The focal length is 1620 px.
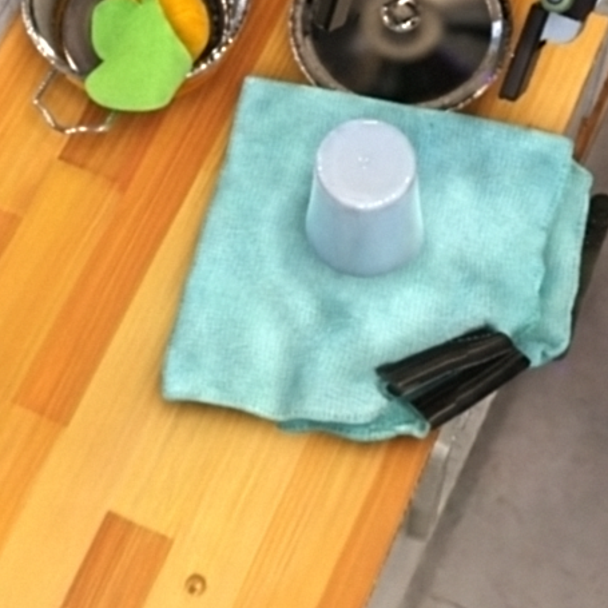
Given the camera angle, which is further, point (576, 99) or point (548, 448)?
point (548, 448)

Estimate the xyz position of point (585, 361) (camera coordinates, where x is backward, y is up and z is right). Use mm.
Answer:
(-1260, -44, 218)

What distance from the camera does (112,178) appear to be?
0.690 m

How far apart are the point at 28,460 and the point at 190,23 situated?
0.190m

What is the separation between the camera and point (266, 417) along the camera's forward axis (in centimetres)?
64.4

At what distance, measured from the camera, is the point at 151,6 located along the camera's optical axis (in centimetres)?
64.7

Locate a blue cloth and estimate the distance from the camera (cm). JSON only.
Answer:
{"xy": [275, 290], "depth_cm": 66.0}

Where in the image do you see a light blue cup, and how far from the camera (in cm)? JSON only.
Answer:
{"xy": [365, 162], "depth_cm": 60.9}

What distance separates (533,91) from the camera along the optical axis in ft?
2.302

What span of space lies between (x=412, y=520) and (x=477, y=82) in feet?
0.895

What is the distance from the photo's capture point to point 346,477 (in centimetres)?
64.0

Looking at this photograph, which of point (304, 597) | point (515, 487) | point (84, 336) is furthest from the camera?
point (515, 487)

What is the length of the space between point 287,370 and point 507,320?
3.53 inches

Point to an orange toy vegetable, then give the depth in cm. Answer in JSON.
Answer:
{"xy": [147, 38], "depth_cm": 65.0}

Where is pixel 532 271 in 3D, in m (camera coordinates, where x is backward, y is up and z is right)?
(-0.662, 0.013, 0.093)

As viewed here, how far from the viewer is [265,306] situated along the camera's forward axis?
2.165 feet

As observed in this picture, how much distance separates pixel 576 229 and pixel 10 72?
10.11 inches

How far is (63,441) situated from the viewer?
647 millimetres

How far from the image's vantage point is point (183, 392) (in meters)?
0.642

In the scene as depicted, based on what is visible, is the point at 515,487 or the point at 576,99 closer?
the point at 576,99
